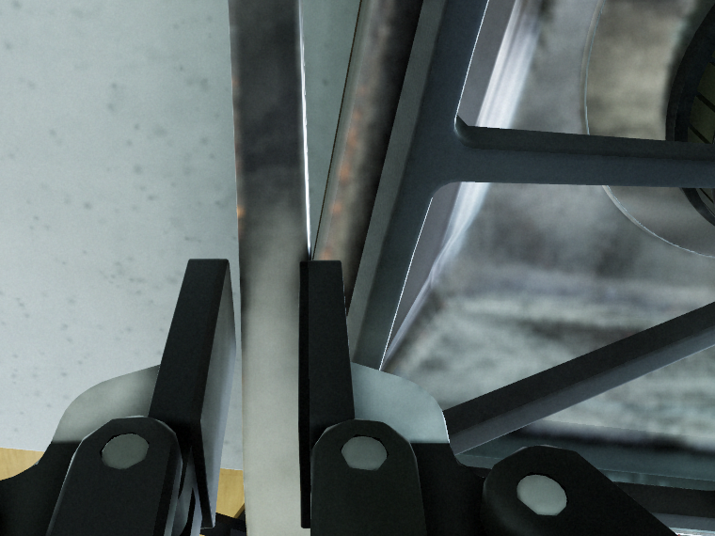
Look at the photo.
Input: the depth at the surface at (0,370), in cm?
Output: Roughly 24.2 centimetres from the viewpoint.
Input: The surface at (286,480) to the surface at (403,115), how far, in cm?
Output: Approximately 8.6 centimetres.
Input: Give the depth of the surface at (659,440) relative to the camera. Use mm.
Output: I'd say 261 millimetres.
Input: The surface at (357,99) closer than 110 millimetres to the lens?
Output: nope
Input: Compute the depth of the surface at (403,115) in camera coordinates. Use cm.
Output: Estimated at 15.9 centimetres.
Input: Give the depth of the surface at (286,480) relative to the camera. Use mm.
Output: Roughly 144 millimetres.
